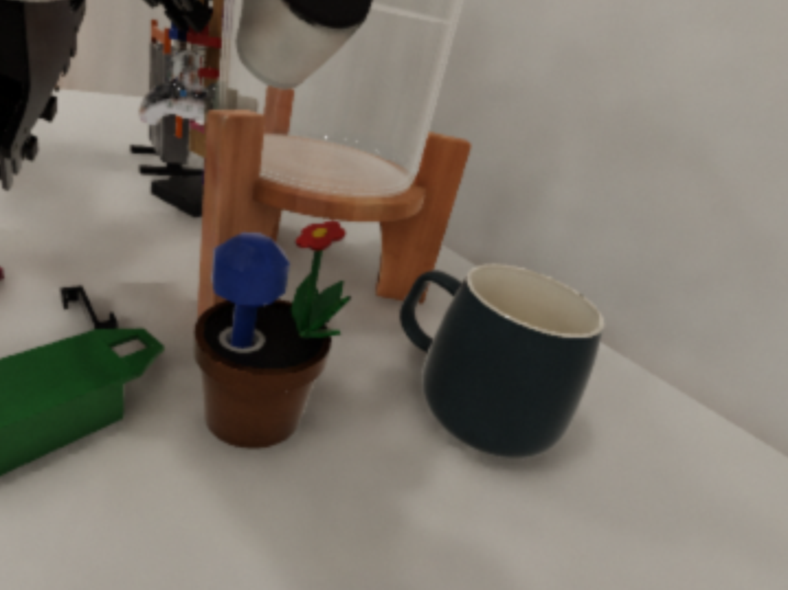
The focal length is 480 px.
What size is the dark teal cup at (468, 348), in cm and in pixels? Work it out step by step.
Physical size ≈ 12.1 cm
Opposite edges: (402, 326), (585, 388)
Size in the image = √((585 - 402)² + (388 - 326)²) = 193 px
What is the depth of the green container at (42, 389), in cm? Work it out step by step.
Physical size ≈ 5.1 cm
Opposite edges: (30, 348), (74, 442)
Size in the image = √((74 - 30)² + (442 - 348)²) = 104 px
Distance from the camera = focal length · physical size / size in the image = 480 · 5.1 / 104 = 23.5 cm
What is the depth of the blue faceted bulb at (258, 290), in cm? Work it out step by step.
Physical size ≈ 3.1 cm
Opposite edges: (212, 290), (285, 290)
Size in the image = 285 - 212 = 73 px
Distance from the camera = focal length · physical size / size in the image = 480 · 3.1 / 73 = 20.4 cm
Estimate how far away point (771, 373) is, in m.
0.358
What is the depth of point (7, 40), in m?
0.175
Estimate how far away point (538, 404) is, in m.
0.247
